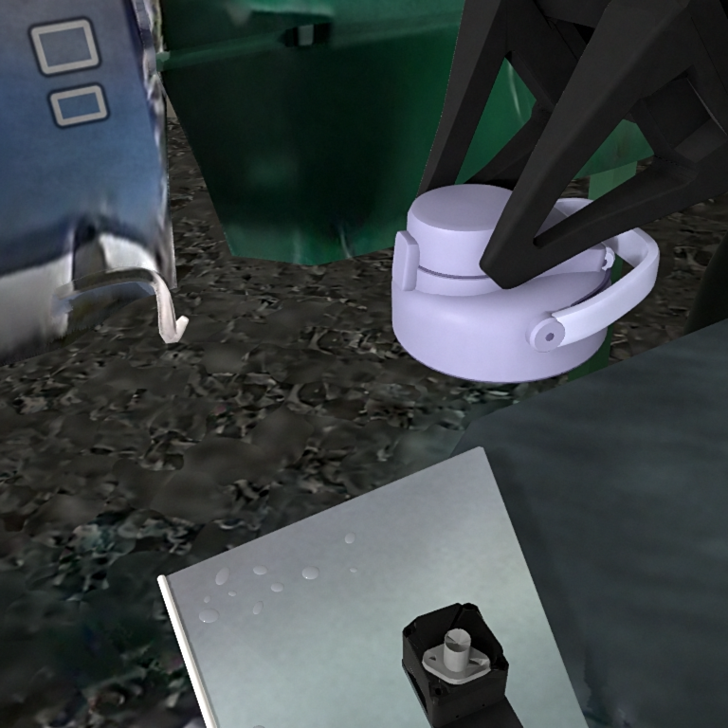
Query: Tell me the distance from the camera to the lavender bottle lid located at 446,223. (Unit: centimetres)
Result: 22.7
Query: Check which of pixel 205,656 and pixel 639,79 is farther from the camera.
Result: pixel 205,656
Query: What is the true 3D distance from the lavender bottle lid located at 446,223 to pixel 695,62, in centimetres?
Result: 7.4
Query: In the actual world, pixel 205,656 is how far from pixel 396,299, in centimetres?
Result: 25.5
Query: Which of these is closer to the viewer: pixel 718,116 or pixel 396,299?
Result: pixel 718,116
